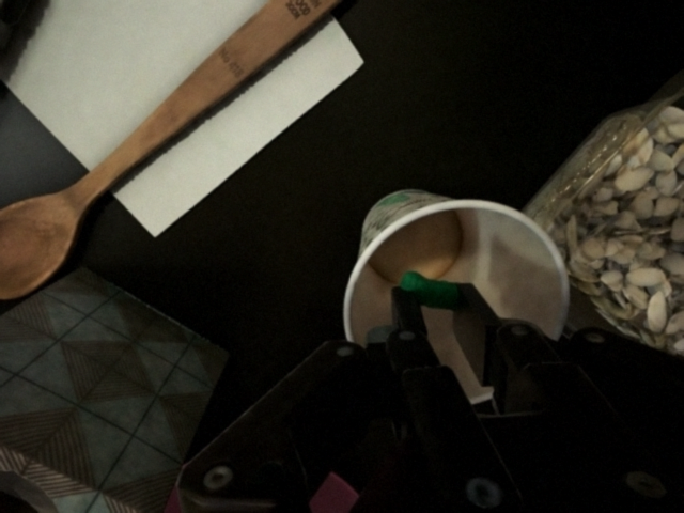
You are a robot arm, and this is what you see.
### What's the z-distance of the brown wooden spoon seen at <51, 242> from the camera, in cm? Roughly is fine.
Somewhere near 26 cm.

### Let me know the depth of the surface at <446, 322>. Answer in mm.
It's 233 mm away.

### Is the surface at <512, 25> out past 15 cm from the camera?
Yes.

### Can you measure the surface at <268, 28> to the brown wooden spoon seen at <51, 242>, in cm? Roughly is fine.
That's roughly 18 cm.

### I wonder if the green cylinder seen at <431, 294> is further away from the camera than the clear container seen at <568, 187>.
No.

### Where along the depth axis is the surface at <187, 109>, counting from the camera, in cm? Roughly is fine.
That's 24 cm.

